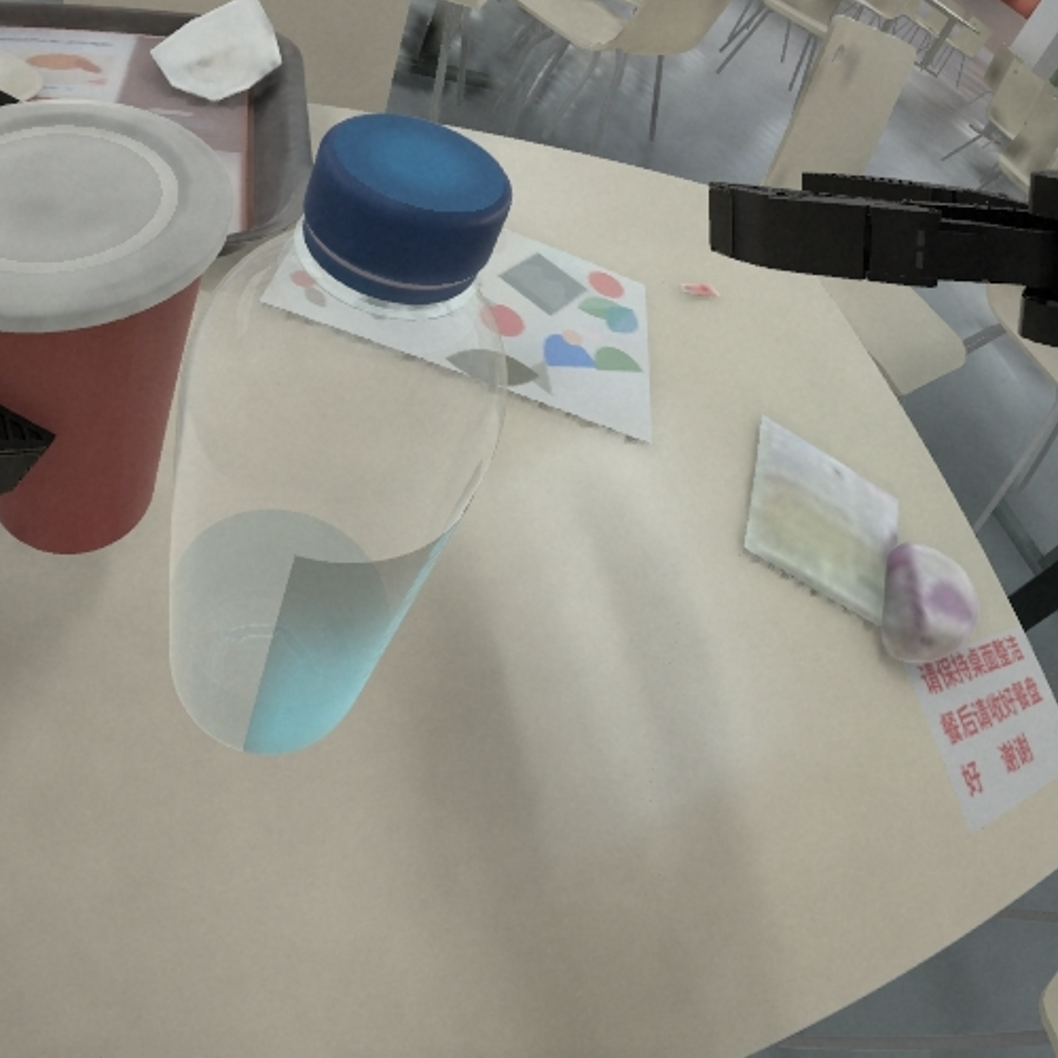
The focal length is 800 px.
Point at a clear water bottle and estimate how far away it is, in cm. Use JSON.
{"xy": [307, 472], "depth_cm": 12.8}
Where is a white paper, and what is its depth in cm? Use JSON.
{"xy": [995, 760], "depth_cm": 35.7}
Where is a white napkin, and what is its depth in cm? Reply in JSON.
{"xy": [202, 51], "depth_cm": 47.3}
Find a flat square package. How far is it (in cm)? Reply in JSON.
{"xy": [792, 517], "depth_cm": 40.7}
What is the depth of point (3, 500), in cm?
21.2
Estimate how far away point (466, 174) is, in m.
0.12
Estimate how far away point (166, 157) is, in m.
0.19
